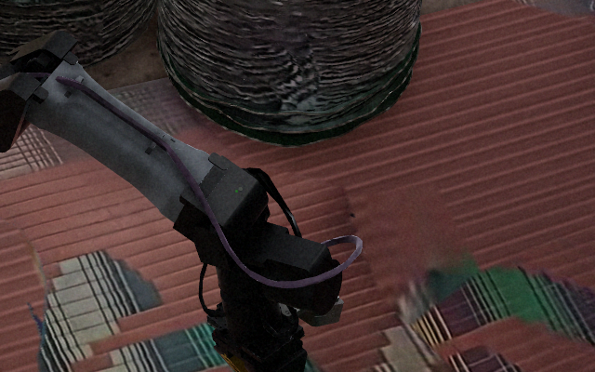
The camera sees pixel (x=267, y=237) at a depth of 1.77 meters.
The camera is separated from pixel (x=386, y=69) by 2.16 meters.
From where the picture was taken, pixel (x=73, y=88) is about 1.74 meters away.
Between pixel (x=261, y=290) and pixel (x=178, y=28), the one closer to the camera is pixel (x=261, y=290).
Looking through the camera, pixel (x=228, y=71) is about 2.13 meters away.
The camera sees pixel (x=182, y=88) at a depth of 2.19 meters.
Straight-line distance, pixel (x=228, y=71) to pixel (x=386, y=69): 0.19 meters.
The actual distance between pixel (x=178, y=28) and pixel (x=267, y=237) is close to 0.47 meters.
